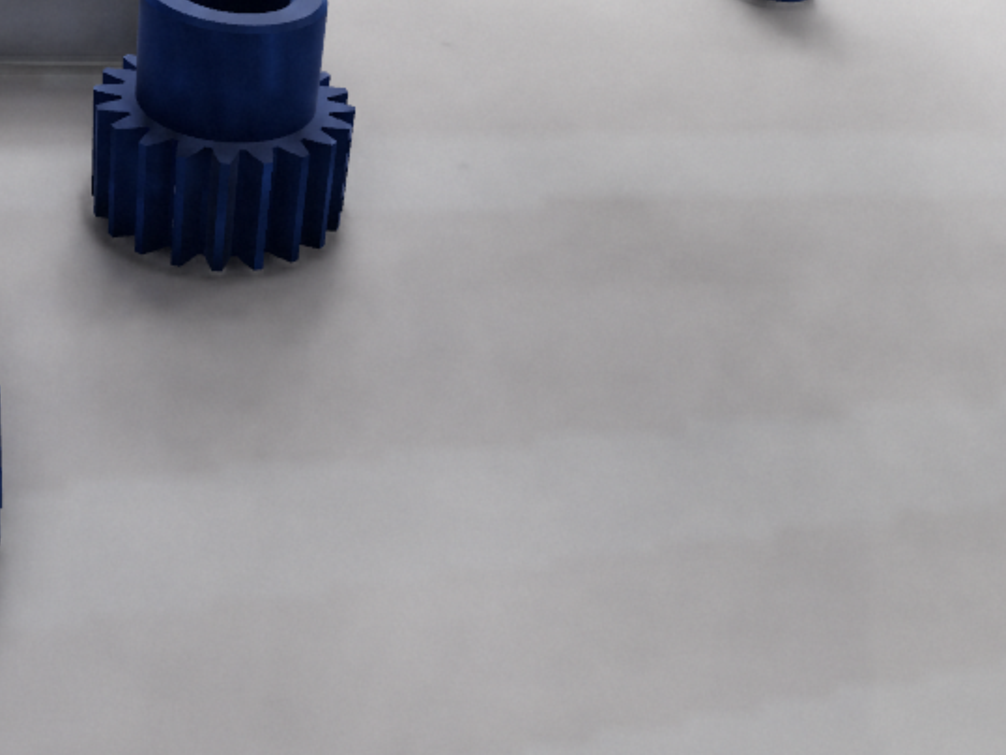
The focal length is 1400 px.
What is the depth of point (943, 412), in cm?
12.1
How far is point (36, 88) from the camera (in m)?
0.14
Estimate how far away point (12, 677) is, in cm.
8.1
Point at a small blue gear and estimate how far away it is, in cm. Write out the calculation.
Location: (258, 111)
Edge pixels: (93, 107), (354, 116)
Span in the image = √((354 − 93)² + (116 − 107)²) = 261 px
Physical span ≈ 2.2 cm
Depth = focal length × physical span / span in the image = 1400 × 2.2 / 261 = 11.8 cm
